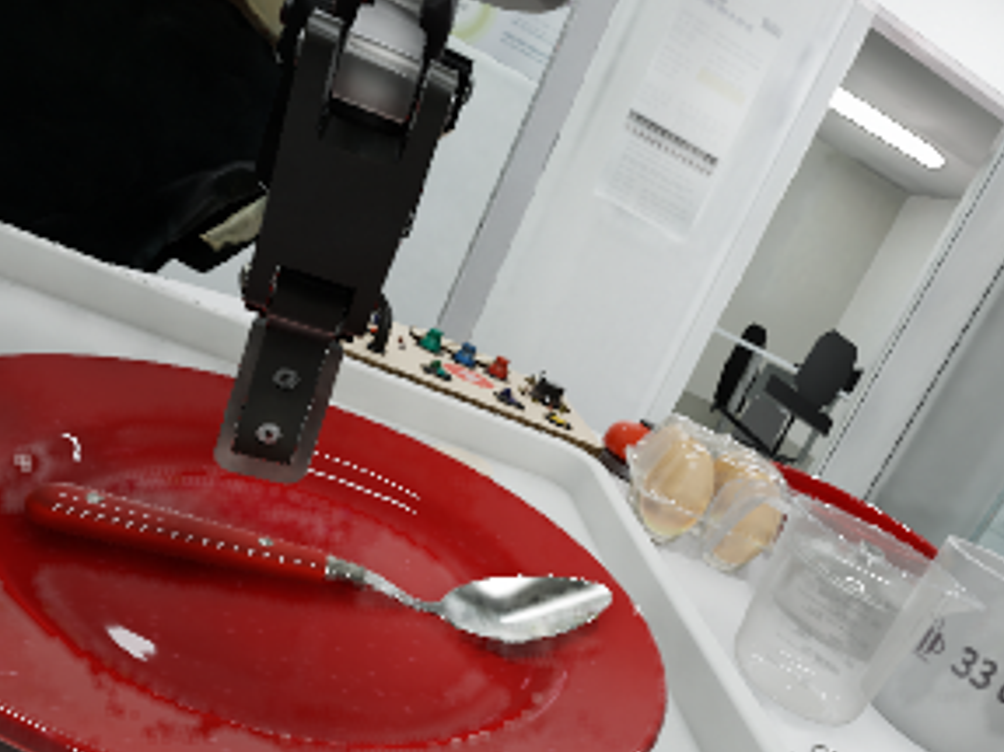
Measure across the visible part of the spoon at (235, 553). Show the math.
Physical size ≈ 18.2 cm
Opposite edges: (28, 515), (590, 619)
Size in pixels = √((590 − 28)² + (619 − 515)²) = 572 px
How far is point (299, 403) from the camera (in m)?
0.186
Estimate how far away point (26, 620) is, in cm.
18.4
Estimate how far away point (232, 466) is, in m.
0.194
